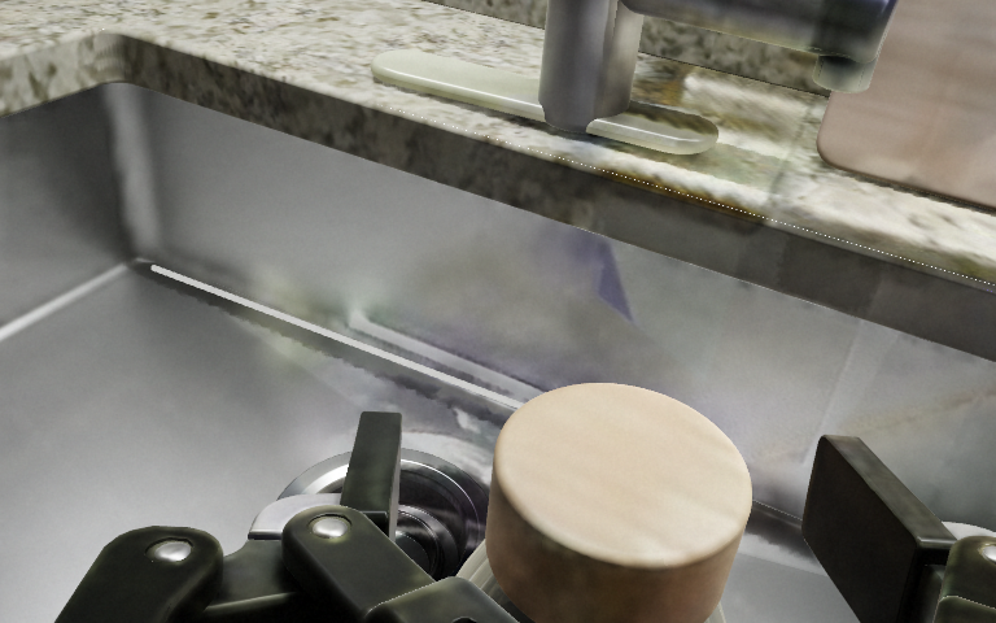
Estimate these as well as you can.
Query: How far are you from the spot at pixel (748, 366)? Measure from the fingertips. Reply in plain English.
Result: Distance is 287 mm.
Query: how far do my fingers have to go to hit the spot at pixel (656, 14), each way
Reply in plain English.
Result: The move is 65 mm right, 84 mm up and 262 mm forward.
Query: How far forward of the tool tip is the spot at pixel (276, 95), along the tool axis? Reply in plain English.
Result: 348 mm more.
Query: Determine the left-right offset of the spot at pixel (276, 95) from the fingertips. Reply in plain English.
Result: Probably 123 mm left.
